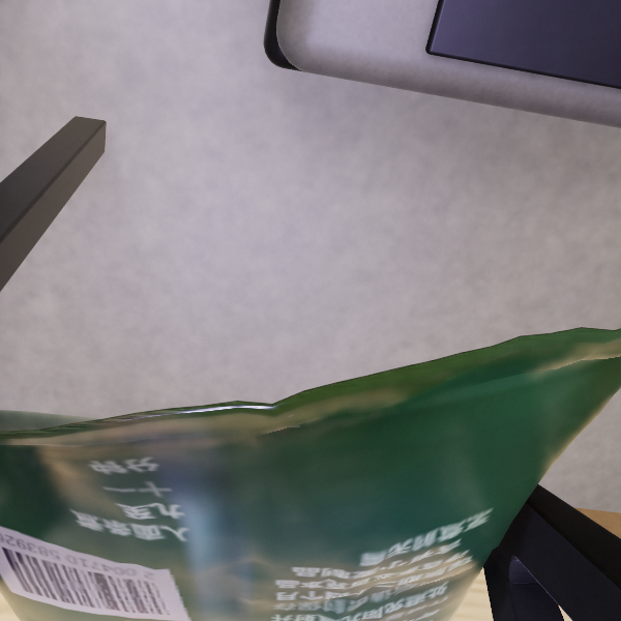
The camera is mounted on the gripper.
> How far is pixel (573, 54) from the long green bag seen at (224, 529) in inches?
Roughly 28.8 in
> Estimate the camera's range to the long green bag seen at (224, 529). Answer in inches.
Roughly 3.2 in
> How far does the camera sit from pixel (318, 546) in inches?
Roughly 3.2 in
